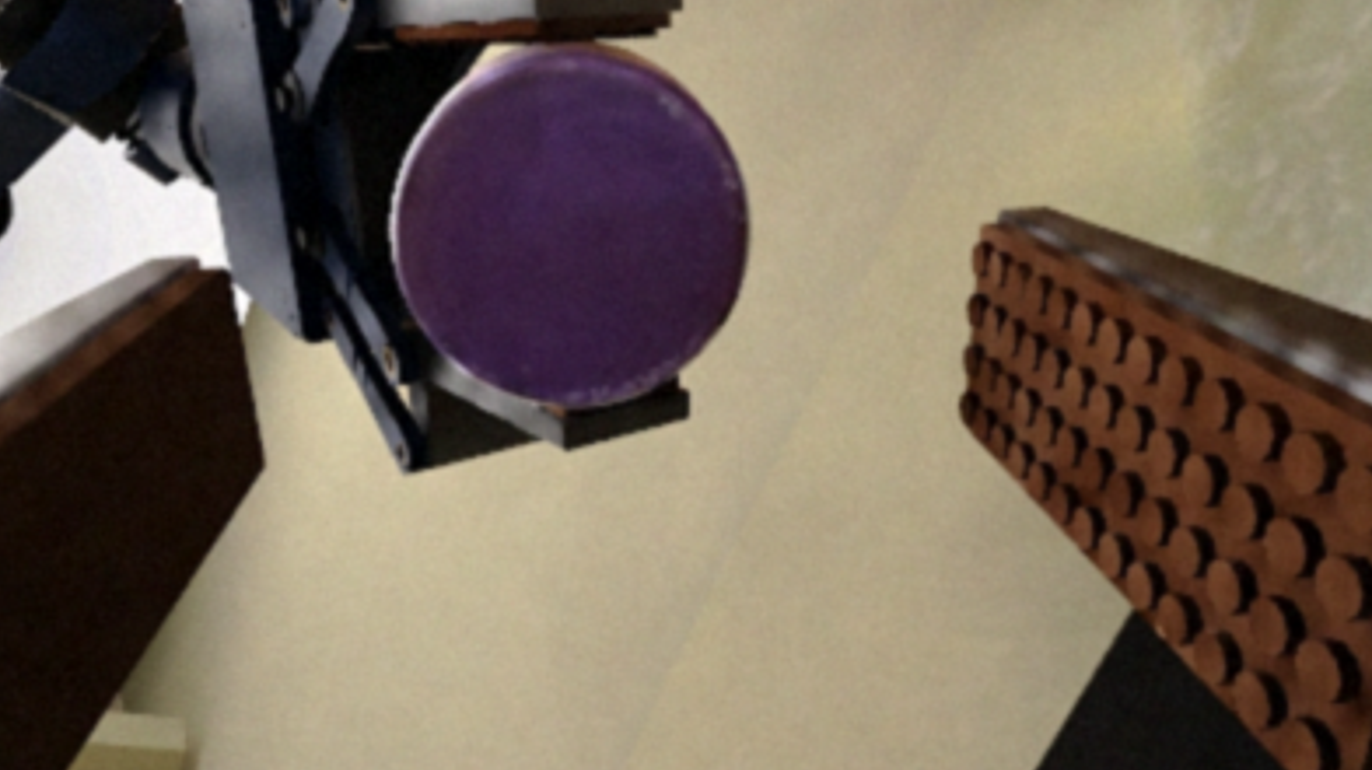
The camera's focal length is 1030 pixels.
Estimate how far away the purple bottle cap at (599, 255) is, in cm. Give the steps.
Actual size ≈ 4.7 cm
Endpoints: (443, 98), (699, 355)
Size in pixels = √((699 − 443)² + (355 − 98)²) = 363 px
Distance from the camera = focal length × actual size ÷ size in pixels = 1030 × 4.7 ÷ 363 = 13.3 cm
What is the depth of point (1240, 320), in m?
0.061
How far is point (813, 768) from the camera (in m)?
0.642
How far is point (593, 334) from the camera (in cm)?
13.7
